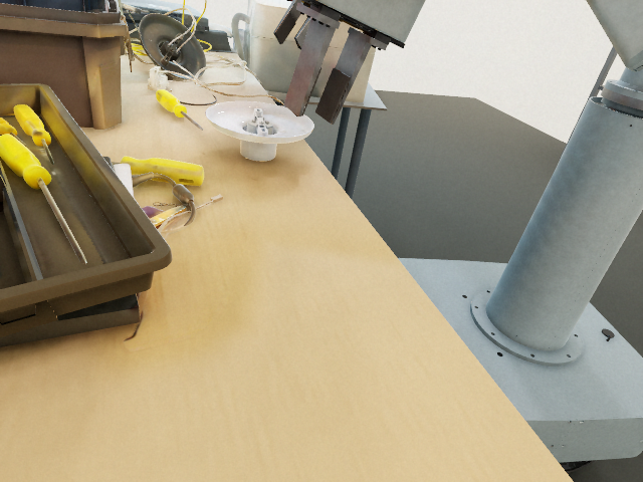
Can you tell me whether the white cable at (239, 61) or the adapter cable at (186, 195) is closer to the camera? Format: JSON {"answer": "adapter cable"}
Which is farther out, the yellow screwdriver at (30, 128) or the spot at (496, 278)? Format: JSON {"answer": "spot at (496, 278)"}
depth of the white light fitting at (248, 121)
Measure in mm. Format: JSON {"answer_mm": 579}
